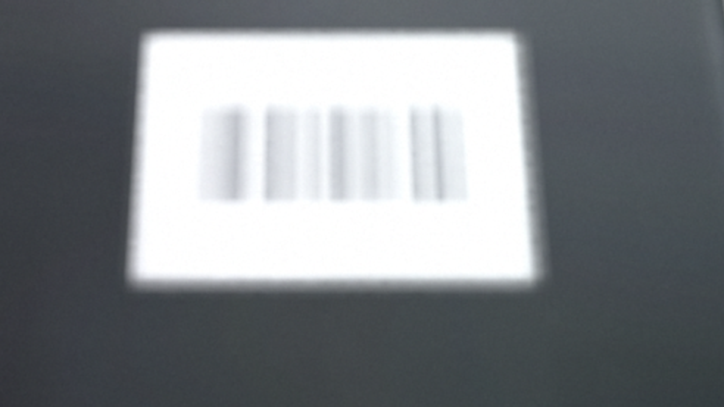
[request] Give me the direct distance from the surface at (x=100, y=401) to the surface at (x=458, y=360).
[A] 8.6 cm [B] 5.1 cm [C] 3.0 cm [D] 14.8 cm
[reply] C
[request] Does the surface at (x=627, y=37) sit beyond the 6 cm mark from the camera?
[A] Yes [B] No
[reply] A
[request] How far away from the viewer does the surface at (x=100, y=401) sit?
[A] 2.1 cm [B] 8.6 cm [C] 4.2 cm
[reply] B
[request] Less than 6 cm between the lens and the surface at (x=381, y=143)?
[A] Yes [B] No
[reply] B
